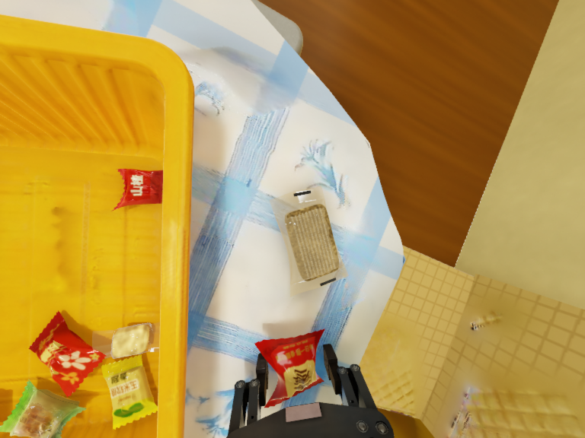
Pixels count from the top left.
how much further forward from the fingertips to the spot at (x=151, y=150)
Approx. 0.5 centimeters
to point at the spot at (x=151, y=150) how must the gripper move in left right and up down
Left by 11.1 centimeters, up by 17.4 centimeters
